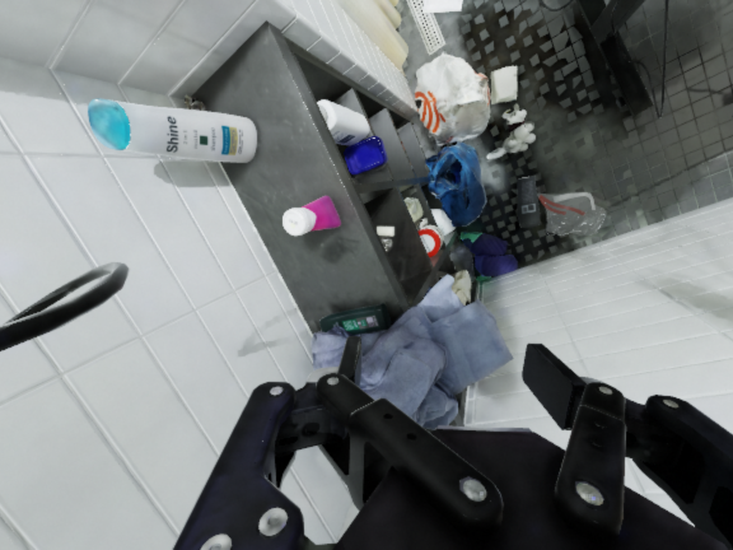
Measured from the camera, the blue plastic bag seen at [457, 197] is 43.5 in away.
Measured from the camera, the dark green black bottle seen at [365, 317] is 20.6 in away.
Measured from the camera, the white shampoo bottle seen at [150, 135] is 14.8 in away.
